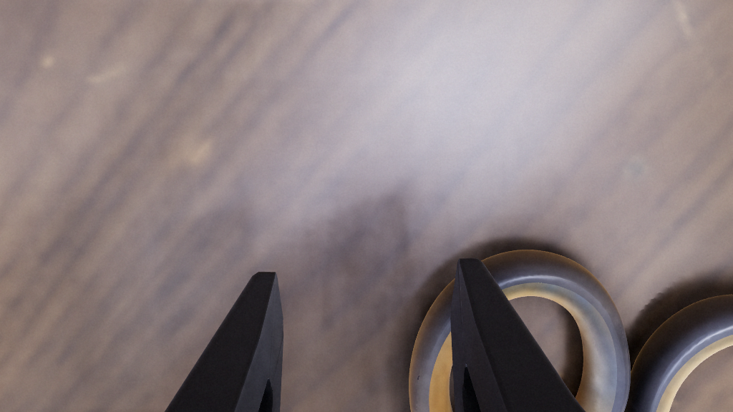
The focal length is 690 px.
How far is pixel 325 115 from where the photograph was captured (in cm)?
12.5

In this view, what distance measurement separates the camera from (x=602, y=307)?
0.121 m

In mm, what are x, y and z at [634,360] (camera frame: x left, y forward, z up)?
(-54, 139, -31)

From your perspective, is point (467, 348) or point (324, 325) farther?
point (324, 325)

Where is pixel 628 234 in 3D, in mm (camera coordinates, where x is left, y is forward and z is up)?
(-50, 132, -5)

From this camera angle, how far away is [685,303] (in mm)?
136

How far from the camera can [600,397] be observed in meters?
0.128

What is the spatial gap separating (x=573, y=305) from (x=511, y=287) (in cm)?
1.2

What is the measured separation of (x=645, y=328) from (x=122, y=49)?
112mm

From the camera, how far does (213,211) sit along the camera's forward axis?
130 millimetres

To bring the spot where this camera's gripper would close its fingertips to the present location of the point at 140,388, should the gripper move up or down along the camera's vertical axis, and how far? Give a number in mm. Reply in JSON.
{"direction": "down", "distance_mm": 24}

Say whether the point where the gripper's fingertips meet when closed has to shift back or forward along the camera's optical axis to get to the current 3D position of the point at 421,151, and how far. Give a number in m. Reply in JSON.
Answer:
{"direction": "forward", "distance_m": 0.022}

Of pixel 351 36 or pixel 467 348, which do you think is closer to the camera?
pixel 467 348

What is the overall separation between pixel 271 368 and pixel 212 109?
5.1 cm

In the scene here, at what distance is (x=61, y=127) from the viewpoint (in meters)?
0.125

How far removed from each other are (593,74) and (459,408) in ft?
0.211

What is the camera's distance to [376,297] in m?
0.135

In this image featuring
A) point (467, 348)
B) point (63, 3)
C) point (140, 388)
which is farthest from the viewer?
point (140, 388)

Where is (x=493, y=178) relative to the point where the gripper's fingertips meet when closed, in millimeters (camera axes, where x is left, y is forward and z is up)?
(-24, 24, 18)

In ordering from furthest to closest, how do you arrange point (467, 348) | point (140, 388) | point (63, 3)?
point (140, 388) → point (63, 3) → point (467, 348)

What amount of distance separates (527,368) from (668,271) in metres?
0.073

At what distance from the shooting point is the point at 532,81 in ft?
0.406

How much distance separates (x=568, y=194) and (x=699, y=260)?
3.0cm

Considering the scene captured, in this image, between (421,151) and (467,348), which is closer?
(467,348)

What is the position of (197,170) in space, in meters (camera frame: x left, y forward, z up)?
(0.031, 0.128, 0.007)

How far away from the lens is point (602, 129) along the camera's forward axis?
126 mm

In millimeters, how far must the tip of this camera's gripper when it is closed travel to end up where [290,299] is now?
34
